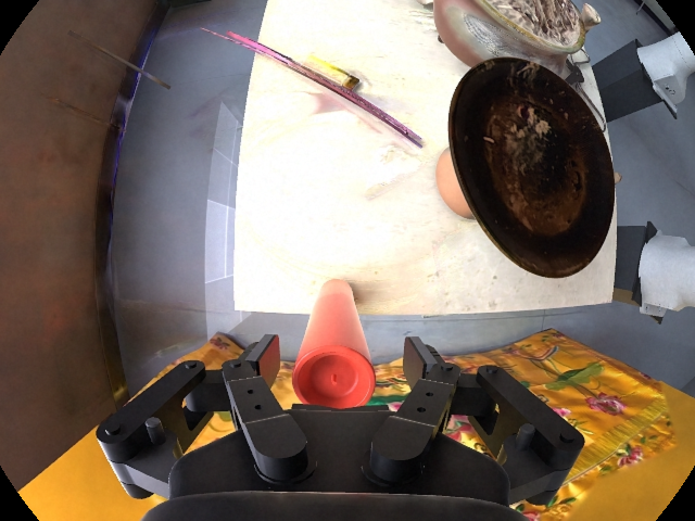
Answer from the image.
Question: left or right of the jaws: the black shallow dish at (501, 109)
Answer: right

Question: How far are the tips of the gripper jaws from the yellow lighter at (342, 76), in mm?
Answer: 307 mm

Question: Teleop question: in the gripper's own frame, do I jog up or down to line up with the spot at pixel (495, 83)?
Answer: up

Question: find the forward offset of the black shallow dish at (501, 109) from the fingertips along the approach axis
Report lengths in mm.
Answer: 49 mm

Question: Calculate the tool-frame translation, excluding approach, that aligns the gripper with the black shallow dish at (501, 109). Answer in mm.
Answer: right by 130 mm; up by 172 mm

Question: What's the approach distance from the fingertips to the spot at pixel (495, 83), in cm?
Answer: 4.3 cm

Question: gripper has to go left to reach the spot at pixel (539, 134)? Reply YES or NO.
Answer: NO

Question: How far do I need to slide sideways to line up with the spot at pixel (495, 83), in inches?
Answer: right by 4.9 in

